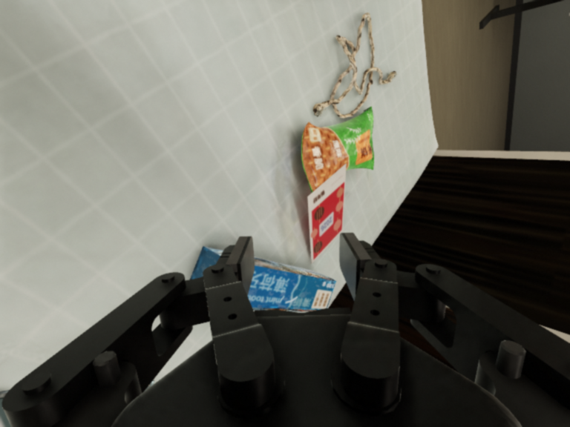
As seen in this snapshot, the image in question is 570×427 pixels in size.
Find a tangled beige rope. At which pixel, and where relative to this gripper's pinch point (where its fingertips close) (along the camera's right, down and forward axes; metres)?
(352, 64), offset (0.089, -0.232, 0.231)

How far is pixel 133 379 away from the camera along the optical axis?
72 mm

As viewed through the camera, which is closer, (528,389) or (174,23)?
(528,389)

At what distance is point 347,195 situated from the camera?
48.8cm

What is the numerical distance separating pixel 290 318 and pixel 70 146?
228 mm

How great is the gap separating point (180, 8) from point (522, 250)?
926 mm

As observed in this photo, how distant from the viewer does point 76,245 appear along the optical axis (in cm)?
22.5

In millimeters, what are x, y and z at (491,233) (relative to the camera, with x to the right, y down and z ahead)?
(602, 57, 794)

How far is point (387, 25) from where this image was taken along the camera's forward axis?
47.9cm

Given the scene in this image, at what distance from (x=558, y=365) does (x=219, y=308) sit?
0.083 metres

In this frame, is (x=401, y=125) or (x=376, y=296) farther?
(x=401, y=125)

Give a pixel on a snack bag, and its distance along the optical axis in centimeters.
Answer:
(316, 144), 35.9 centimeters

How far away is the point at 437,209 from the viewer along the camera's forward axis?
913 mm

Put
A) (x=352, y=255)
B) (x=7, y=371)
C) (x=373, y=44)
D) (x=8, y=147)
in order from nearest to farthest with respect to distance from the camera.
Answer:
1. (x=352, y=255)
2. (x=8, y=147)
3. (x=7, y=371)
4. (x=373, y=44)

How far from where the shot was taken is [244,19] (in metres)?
0.293

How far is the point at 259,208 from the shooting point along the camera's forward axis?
35.2 centimetres

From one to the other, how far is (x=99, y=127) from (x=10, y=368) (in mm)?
200

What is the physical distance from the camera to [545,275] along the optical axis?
685 mm

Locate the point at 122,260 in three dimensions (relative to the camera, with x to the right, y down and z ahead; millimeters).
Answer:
(-149, 43, 251)
